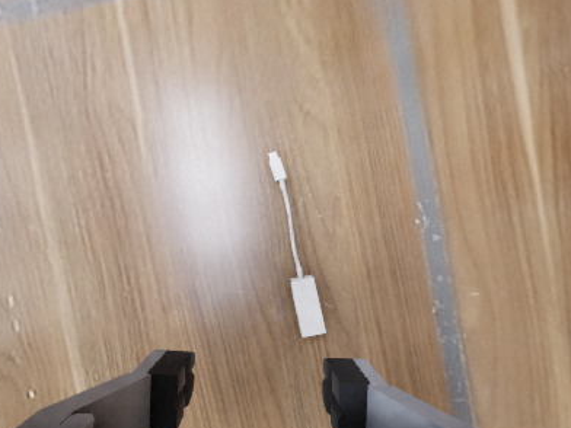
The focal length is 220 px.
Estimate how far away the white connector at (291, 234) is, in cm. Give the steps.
True size ≈ 16.4 cm
Edges: (273, 153), (313, 334)
Apparent size = √((313 - 273)² + (334 - 153)²) = 185 px
Depth = focal length · true size / apparent size = 220 · 16.4 / 185 = 19.5 cm
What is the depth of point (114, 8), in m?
0.204
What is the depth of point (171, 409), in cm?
6.7
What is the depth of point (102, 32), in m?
0.204
